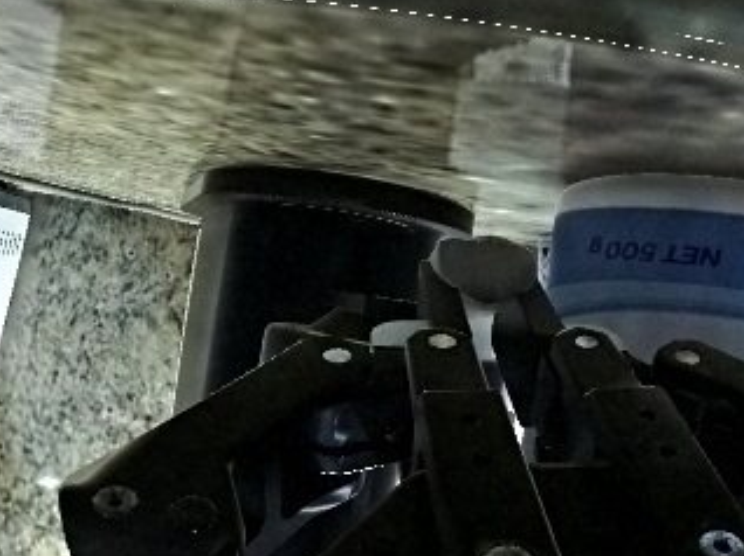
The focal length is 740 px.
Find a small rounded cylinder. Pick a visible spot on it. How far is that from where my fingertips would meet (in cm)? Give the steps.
Where the fingertips would meet: at (471, 299), depth ≈ 16.9 cm
Small rounded cylinder: at (485, 281), depth ≈ 14.8 cm
Forward = object depth - fingertip depth = 14.8 - 16.9 = -2.1 cm
Right of the fingertips ≈ -0.1 cm
Down from the fingertips ≈ -0.7 cm
Distance = sqrt(forward^2 + right^2 + down^2) = sqrt((-2.1)^2 + (-0.1)^2 + (-0.7)^2) = 2.2 cm
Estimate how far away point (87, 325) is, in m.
0.73
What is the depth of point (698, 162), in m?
0.18
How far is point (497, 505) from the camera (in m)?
0.08
